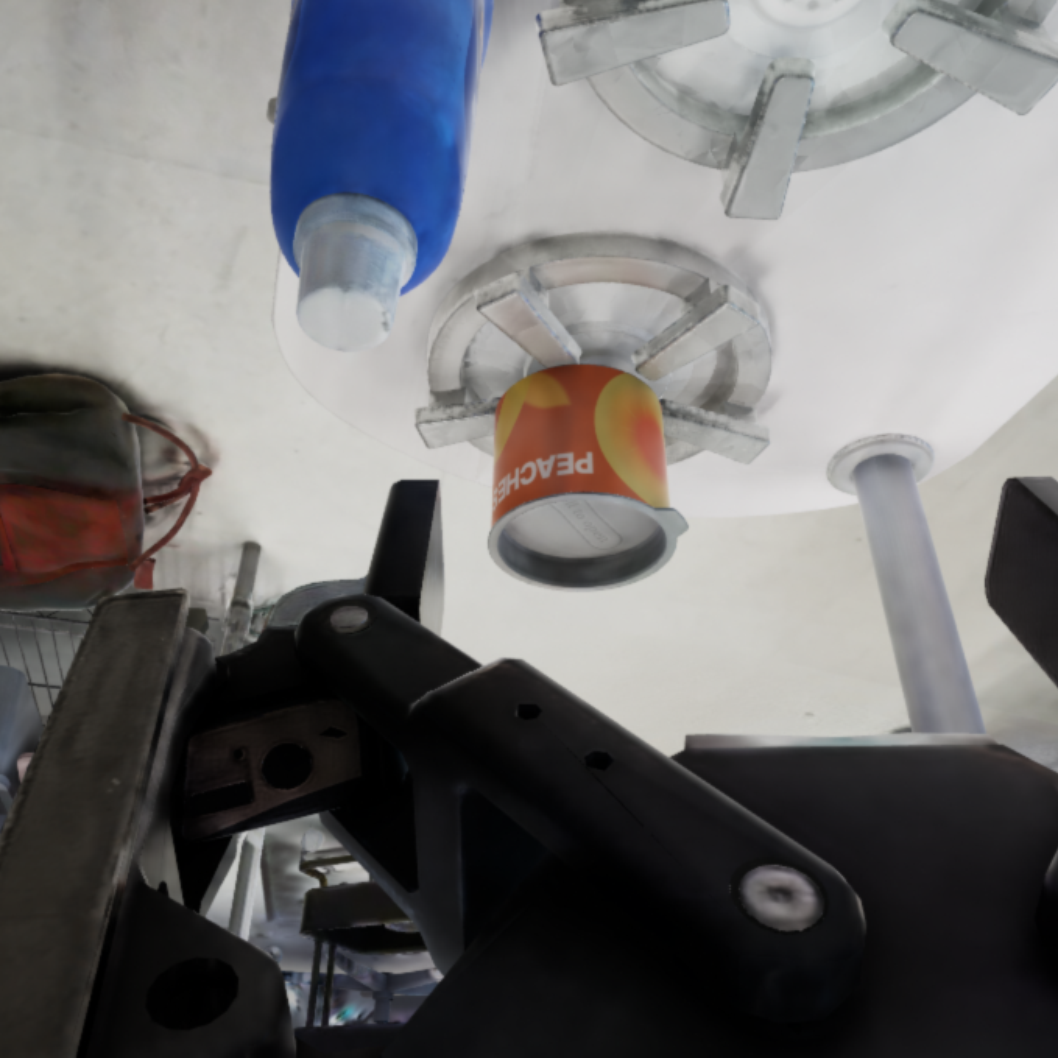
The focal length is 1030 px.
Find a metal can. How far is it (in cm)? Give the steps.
Position in the image: (569, 409)
Edges: (494, 450), (663, 430)
Size in the image = √((663 - 494)² + (450 - 430)²) = 170 px
Physical size ≈ 6.1 cm
Depth = focal length · physical size / size in the image = 1030 · 6.1 / 170 = 37.0 cm
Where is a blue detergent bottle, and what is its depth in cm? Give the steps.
Position in the image: (370, 98)
Edges: (282, 59), (478, 91)
Size in the image = √((478 - 282)² + (91 - 59)²) = 199 px
Physical size ≈ 4.3 cm
Depth = focal length · physical size / size in the image = 1030 · 4.3 / 199 = 22.3 cm
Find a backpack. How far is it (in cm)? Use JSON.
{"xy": [72, 530], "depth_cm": 108.3}
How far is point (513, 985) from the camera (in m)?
0.07
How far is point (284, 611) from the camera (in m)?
0.13
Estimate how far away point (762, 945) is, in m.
0.07
